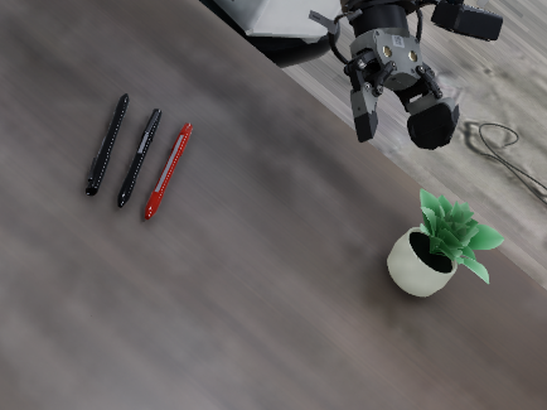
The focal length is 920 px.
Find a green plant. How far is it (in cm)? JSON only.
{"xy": [444, 244], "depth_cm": 85.2}
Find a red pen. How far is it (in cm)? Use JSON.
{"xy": [183, 138], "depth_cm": 85.2}
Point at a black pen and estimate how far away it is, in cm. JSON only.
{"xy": [122, 192], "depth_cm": 75.3}
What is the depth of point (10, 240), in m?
0.664
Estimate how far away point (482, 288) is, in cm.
97.2
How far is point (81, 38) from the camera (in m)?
0.898
